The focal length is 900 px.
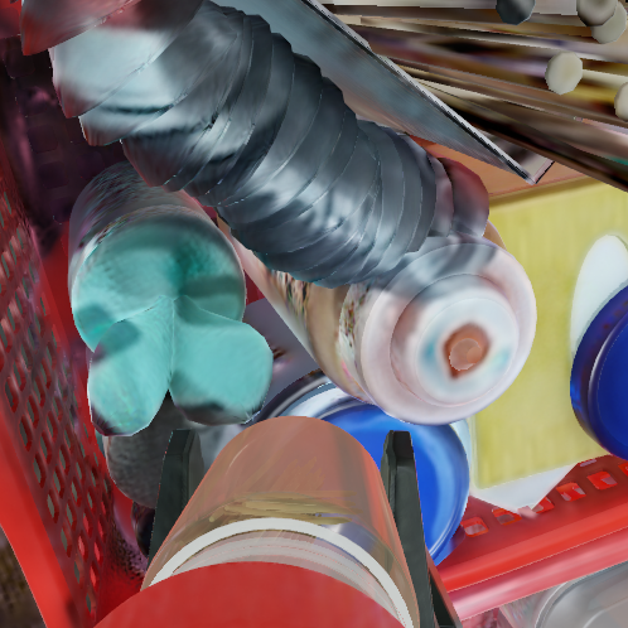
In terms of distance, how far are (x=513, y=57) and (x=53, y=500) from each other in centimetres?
24.3

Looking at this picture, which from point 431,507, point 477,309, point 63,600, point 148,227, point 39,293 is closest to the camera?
point 477,309

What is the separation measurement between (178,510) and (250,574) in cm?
8.9

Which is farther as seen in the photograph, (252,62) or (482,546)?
(482,546)

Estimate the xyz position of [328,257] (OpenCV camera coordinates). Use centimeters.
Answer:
(0.4, -1.4, 22.9)

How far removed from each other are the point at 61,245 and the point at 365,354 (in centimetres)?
17.8

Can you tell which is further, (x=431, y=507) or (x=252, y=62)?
(x=431, y=507)

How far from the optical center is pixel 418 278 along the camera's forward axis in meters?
0.243

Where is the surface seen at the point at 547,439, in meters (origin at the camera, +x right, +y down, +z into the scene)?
(0.094, 0.051, 0.362)

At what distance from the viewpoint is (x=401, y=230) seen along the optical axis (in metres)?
0.242

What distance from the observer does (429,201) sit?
24.4cm

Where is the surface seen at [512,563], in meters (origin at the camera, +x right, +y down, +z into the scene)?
(0.080, 0.100, 0.359)

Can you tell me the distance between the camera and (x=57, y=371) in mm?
358

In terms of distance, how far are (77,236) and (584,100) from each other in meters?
0.203

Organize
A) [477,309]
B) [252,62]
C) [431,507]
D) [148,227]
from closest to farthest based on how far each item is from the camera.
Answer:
[252,62] < [477,309] < [148,227] < [431,507]

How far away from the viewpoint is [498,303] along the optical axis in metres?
0.244

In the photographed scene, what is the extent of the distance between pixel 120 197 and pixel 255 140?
0.364 ft

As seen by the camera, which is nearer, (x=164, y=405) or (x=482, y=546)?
(x=164, y=405)

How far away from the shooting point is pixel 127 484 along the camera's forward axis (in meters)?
0.318

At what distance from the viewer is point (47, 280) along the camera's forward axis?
0.376 meters

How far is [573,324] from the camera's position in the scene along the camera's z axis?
1.141 feet

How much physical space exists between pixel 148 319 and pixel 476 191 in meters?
0.100

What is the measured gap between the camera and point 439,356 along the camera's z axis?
9.61 inches
